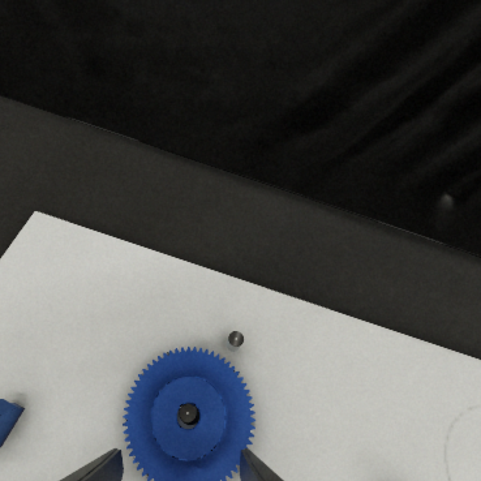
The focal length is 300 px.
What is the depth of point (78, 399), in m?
0.156
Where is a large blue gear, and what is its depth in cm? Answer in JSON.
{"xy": [217, 426], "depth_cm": 13.2}
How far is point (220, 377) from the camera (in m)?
0.151
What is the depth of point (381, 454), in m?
0.145
